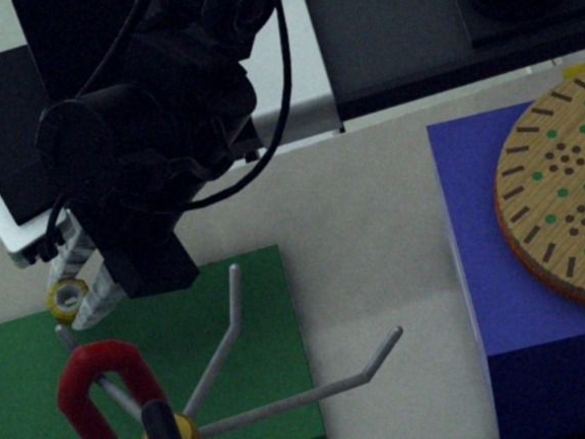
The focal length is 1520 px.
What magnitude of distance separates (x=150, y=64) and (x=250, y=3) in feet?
0.21

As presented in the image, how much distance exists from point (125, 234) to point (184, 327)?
0.12 metres

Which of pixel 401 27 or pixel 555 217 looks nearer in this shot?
pixel 555 217

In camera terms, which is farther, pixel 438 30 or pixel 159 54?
pixel 438 30

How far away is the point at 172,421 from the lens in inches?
21.93

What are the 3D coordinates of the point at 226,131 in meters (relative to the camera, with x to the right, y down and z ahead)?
(-0.037, -0.050, 0.857)

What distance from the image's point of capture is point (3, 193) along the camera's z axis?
850 mm

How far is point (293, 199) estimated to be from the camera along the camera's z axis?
1.05 m

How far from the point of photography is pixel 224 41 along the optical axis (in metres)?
0.83

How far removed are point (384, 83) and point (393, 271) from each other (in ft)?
0.71

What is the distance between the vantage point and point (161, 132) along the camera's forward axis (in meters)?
0.82

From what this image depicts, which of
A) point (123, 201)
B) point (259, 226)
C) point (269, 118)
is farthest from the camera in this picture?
point (269, 118)

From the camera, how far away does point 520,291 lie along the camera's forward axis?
83.9 centimetres

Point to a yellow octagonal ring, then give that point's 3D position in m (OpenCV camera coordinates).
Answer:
(63, 294), at (-0.147, 0.048, 0.978)

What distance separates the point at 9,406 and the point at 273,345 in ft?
0.58

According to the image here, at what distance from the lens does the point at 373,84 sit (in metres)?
1.18

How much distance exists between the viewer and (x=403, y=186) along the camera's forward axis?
1044 millimetres

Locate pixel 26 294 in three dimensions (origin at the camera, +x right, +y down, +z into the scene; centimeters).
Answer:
(-18.4, 5.2, 105.2)
